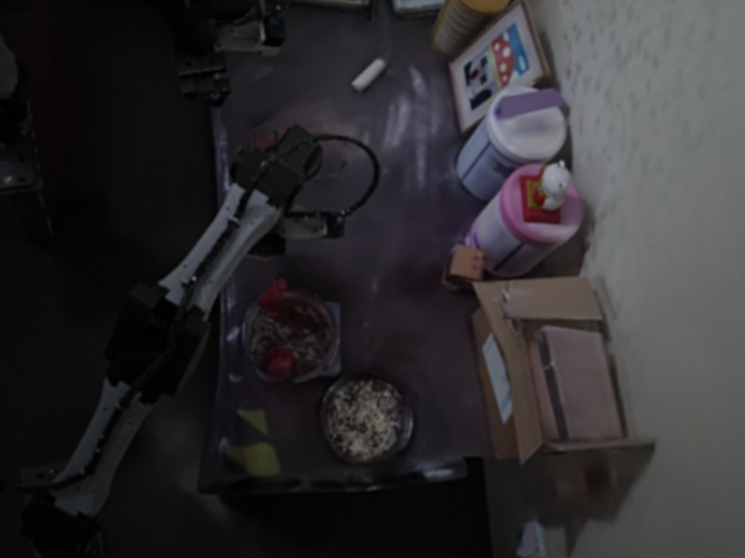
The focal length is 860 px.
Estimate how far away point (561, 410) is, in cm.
119.9
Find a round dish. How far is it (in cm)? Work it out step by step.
Location: (371, 439)
Endpoints: (333, 385), (399, 452)
Apparent span = √((399 - 333)² + (452 - 385)²) = 94 px
Actual span ≈ 14.3 cm
Depth = focal length × actual span / apparent span = 860 × 14.3 / 94 = 130.8 cm
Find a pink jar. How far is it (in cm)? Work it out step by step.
Location: (497, 239)
Endpoints: (478, 215), (530, 268)
Apparent span = √((530 - 478)² + (268 - 215)²) = 74 px
Actual span ≈ 12.3 cm
Depth = focal length × actual span / apparent span = 860 × 12.3 / 74 = 142.9 cm
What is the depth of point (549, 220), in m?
1.314
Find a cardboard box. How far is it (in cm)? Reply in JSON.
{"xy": [513, 433], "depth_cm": 130.3}
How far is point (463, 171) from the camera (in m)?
1.494
